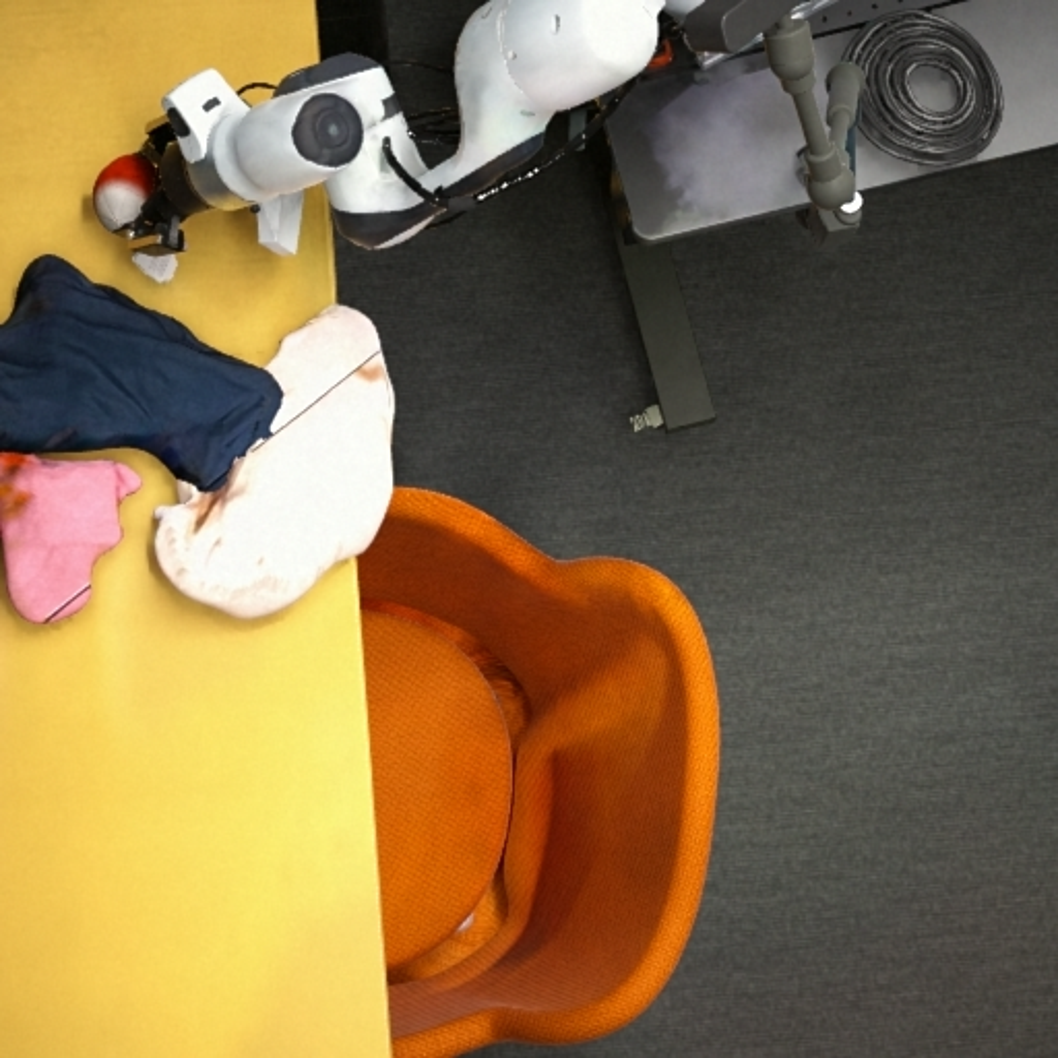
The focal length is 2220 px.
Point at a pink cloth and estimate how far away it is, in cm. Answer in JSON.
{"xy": [69, 527], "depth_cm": 221.2}
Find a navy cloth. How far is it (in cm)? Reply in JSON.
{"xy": [153, 364], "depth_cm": 220.8}
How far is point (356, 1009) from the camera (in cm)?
214.5
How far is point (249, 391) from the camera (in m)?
2.22
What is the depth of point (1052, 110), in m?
2.14
